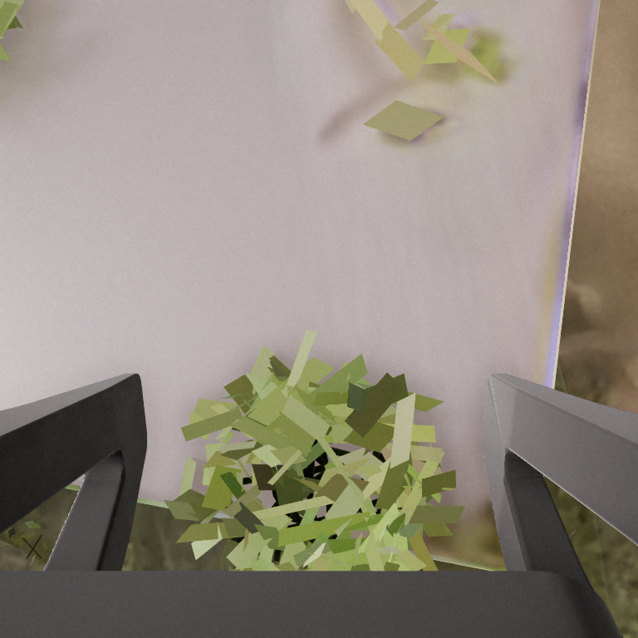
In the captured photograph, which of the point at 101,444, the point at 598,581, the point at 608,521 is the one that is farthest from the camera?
the point at 598,581

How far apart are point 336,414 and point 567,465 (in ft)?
0.169

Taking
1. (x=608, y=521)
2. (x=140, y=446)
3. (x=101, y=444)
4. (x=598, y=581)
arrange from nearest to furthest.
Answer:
1. (x=608, y=521)
2. (x=101, y=444)
3. (x=140, y=446)
4. (x=598, y=581)

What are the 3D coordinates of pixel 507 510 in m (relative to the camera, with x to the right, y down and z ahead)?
(0.028, 0.029, 0.112)

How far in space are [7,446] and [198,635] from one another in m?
0.041

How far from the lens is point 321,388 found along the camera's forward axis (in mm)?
127

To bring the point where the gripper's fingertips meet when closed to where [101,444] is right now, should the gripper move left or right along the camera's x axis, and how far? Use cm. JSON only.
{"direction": "left", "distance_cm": 2.9}

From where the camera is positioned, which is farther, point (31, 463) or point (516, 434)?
point (516, 434)

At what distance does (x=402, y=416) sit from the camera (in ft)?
0.423

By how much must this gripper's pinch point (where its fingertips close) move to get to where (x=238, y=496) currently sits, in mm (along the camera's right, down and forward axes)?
(-14, 17, 6)

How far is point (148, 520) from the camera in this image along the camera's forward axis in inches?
34.72

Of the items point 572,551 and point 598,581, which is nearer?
point 572,551

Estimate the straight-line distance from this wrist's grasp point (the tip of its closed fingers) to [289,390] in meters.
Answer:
0.008

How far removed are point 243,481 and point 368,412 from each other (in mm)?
29

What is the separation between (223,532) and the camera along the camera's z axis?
0.136m

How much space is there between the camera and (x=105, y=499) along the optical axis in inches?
4.36

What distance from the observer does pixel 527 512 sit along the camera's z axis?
0.109 metres

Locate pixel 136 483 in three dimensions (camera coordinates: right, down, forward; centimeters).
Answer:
(-3.0, 2.7, 12.1)

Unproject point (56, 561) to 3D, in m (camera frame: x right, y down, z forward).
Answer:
(-0.037, 0.034, 0.104)

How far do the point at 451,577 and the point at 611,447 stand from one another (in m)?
0.038

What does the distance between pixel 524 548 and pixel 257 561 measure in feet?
0.155

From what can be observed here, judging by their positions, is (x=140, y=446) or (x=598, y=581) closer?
(x=140, y=446)

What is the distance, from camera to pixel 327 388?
12.8cm

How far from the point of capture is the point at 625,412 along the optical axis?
3.45 inches

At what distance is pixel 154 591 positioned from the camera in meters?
0.044

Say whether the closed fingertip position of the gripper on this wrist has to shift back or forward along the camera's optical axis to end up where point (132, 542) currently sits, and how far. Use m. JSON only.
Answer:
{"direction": "forward", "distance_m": 0.749}
